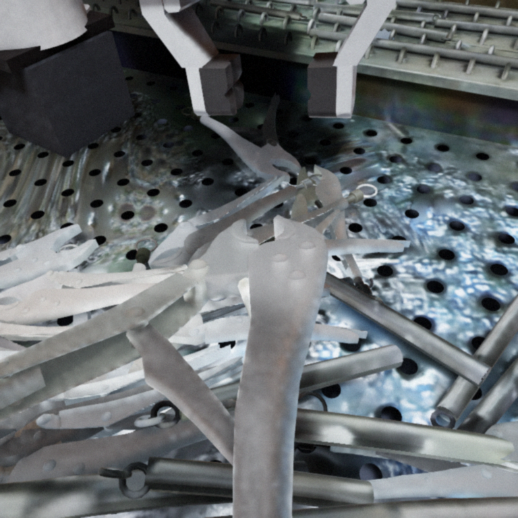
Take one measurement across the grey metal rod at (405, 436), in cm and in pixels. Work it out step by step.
True size ≈ 2.1 cm
Opposite edges: (403, 454), (407, 422)
Apparent size = sqrt((407 - 403)^2 + (454 - 422)^2) = 32 px
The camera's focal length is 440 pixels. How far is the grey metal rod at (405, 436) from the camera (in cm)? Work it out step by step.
Distance = focal length * true size / apparent size = 440 * 2.1 / 32 = 28.9 cm
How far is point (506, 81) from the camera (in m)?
0.555
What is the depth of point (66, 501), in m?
0.237
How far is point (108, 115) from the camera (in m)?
0.664
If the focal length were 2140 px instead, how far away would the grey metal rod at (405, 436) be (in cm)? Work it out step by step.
Distance = focal length * true size / apparent size = 2140 * 2.1 / 32 = 140.4 cm
